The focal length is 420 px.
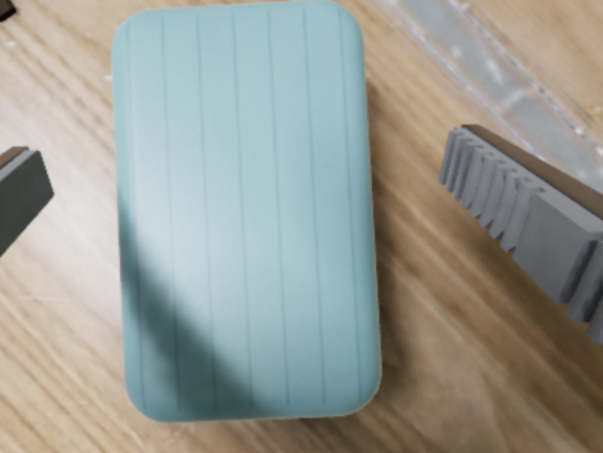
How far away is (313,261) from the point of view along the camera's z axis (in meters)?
0.111

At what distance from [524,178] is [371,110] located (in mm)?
98

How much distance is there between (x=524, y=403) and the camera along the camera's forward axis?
0.535ft

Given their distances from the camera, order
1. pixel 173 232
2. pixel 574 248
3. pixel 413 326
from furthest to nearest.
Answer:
pixel 413 326 → pixel 173 232 → pixel 574 248

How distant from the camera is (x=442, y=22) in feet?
0.564

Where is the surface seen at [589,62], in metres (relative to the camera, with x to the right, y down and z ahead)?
(0.105, -0.061, 0.177)

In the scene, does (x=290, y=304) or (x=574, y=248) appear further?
(x=290, y=304)

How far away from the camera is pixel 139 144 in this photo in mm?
109

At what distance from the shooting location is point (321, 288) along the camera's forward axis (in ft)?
0.362

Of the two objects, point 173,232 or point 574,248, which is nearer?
point 574,248

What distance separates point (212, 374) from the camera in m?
0.105

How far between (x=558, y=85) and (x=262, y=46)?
4.79 inches

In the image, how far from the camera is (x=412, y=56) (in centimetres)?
17.0

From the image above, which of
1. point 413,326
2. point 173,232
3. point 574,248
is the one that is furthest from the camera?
point 413,326

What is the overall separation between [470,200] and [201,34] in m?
0.080

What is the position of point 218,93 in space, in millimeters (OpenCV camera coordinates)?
(-23, -35, 112)

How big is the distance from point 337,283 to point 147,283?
5.0 cm

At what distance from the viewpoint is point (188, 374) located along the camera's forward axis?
105 millimetres

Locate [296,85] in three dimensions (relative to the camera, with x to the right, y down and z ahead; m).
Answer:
(-0.003, -0.037, 0.114)

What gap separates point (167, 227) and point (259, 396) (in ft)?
0.165

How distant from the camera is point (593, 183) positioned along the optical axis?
0.567 ft

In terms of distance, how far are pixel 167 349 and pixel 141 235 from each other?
0.031 meters
